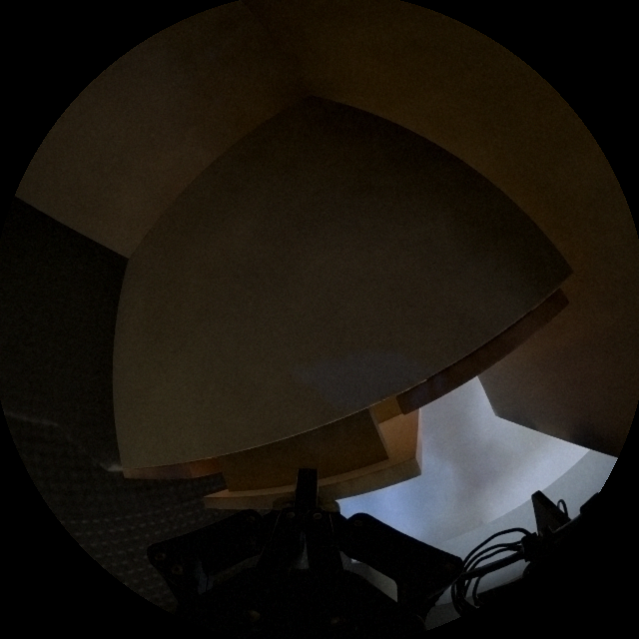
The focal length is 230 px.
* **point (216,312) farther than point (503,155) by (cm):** 11.8
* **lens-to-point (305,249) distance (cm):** 18.3
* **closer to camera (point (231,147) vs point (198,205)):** point (198,205)
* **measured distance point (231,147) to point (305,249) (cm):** 42.7
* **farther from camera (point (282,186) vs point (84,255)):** point (84,255)
